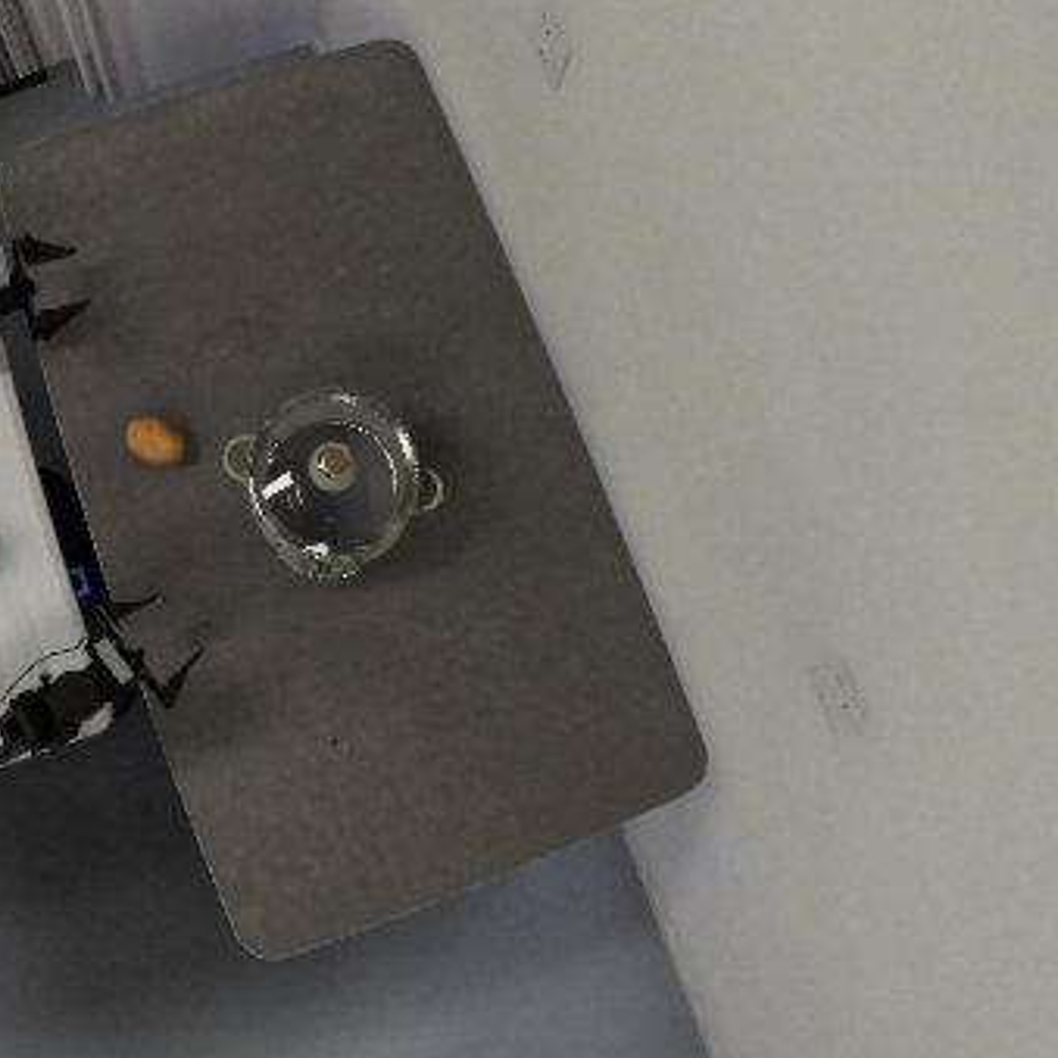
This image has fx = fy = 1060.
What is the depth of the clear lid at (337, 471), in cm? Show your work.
Actual size ≈ 23.7 cm
Edges: (246, 471), (418, 471)
Apparent size = 418 - 246 = 172 px
Depth = focal length · actual size / apparent size = 1060 · 23.7 / 172 = 146.1 cm
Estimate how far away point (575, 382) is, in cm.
162.5
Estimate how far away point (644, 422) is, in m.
1.416
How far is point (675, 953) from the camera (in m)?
2.181
